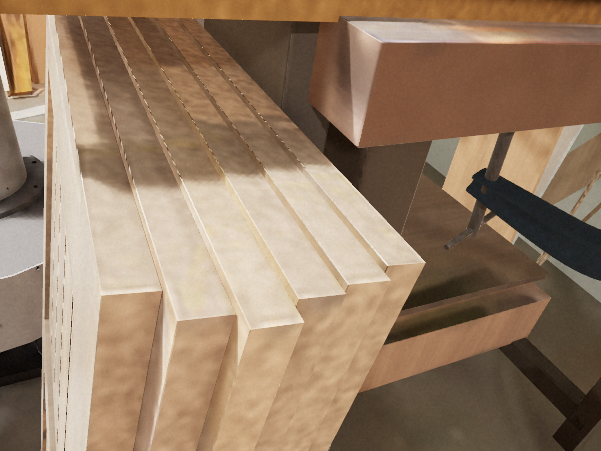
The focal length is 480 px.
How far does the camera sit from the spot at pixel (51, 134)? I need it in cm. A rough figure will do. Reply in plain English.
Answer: 42 cm from the camera.
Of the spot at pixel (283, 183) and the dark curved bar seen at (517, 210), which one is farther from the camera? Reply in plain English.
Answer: The dark curved bar seen at (517, 210) sits farther back.
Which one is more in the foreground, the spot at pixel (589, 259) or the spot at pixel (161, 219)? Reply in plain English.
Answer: Closer: the spot at pixel (161, 219)
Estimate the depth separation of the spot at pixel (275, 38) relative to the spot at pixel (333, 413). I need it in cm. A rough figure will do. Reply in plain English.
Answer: It's 4 cm deeper.
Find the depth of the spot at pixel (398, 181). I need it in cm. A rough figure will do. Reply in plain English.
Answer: Around 26 cm.
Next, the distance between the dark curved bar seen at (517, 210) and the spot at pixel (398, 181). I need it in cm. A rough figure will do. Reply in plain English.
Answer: Estimated: 23 cm.
